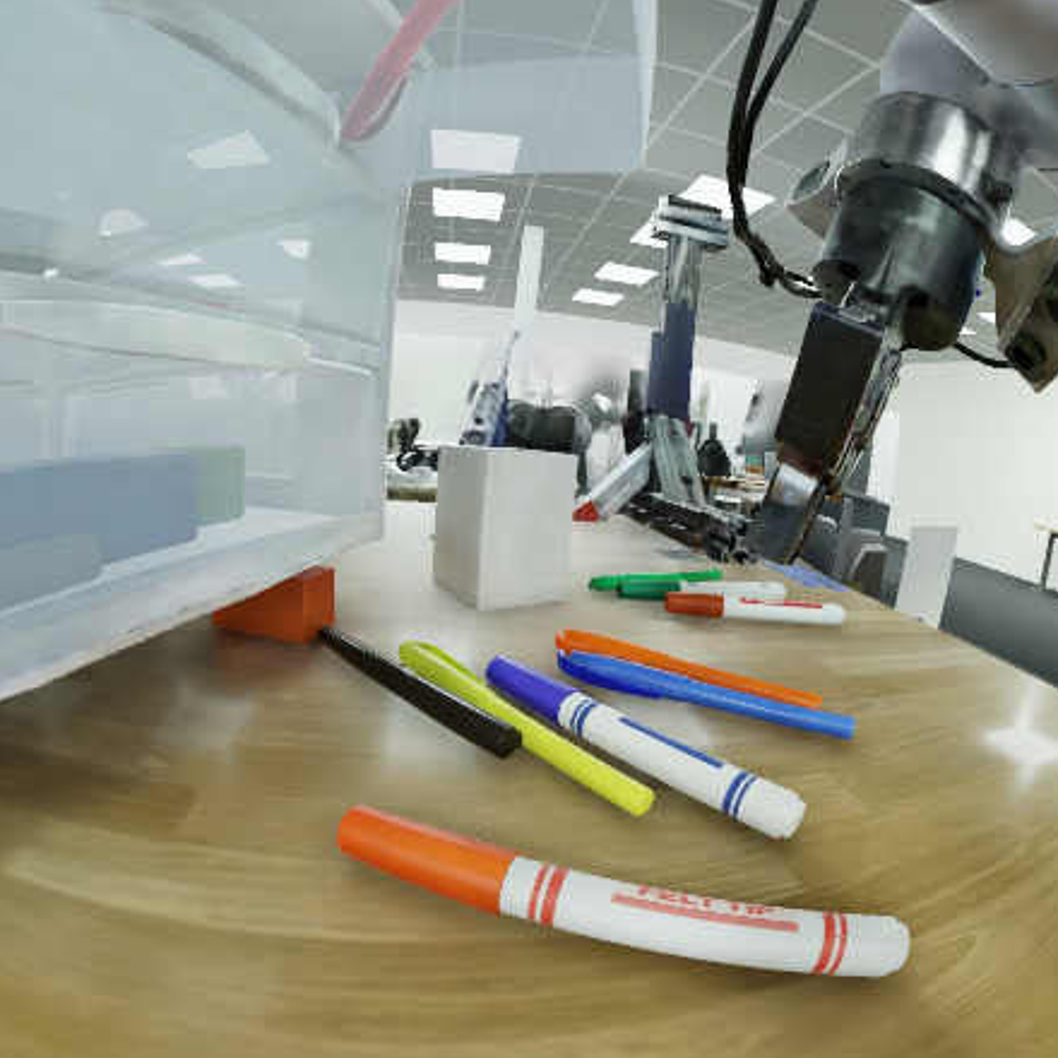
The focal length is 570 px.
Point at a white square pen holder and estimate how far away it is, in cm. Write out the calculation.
Position in the image: (508, 520)
Edges: (497, 608), (509, 447)
Size in pixels = √((509 − 497)² + (608 − 447)²) = 161 px
Real size ≈ 9.5 cm
Depth = focal length × real size / size in pixels = 570 × 9.5 / 161 = 33.6 cm
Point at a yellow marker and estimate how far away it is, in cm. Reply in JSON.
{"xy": [554, 744], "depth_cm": 17.9}
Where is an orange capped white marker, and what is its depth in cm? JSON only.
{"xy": [857, 938], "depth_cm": 9.3}
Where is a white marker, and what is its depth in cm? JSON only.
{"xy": [777, 809], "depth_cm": 14.4}
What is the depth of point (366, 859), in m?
0.12
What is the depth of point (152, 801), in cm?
12.5
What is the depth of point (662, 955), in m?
0.11
